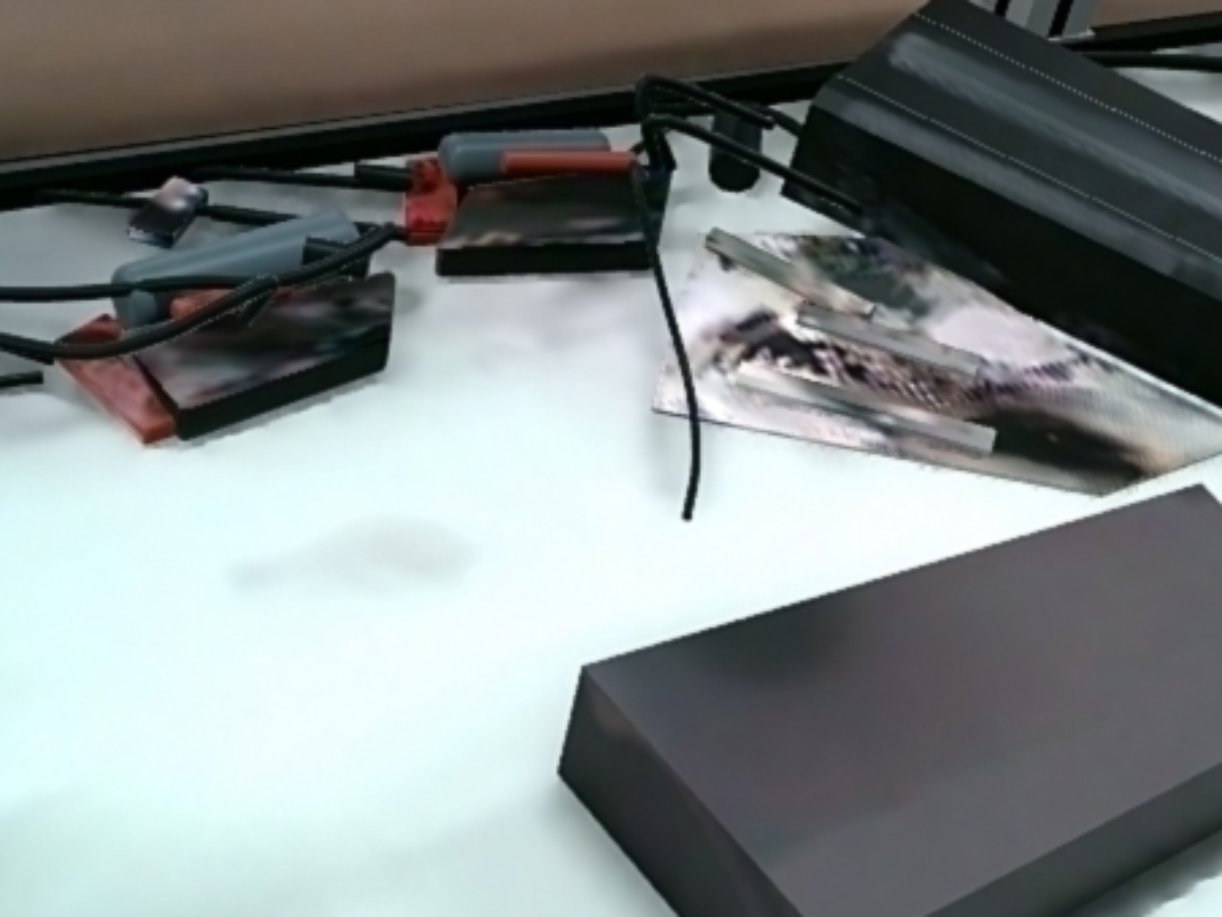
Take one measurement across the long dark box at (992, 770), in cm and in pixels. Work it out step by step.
Actual size ≈ 11.8 cm
Edge pixels: (886, 576), (1070, 912)
Size in pixels = √((1070 - 886)² + (912 - 576)²) = 383 px
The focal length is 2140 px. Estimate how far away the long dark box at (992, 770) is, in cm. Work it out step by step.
Depth = focal length · actual size / size in pixels = 2140 · 11.8 / 383 = 65.9 cm
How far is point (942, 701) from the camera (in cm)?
64.8
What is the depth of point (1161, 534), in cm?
72.9
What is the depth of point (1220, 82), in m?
1.066
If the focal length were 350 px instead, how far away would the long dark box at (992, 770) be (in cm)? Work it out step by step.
Depth = focal length · actual size / size in pixels = 350 · 11.8 / 383 = 10.8 cm
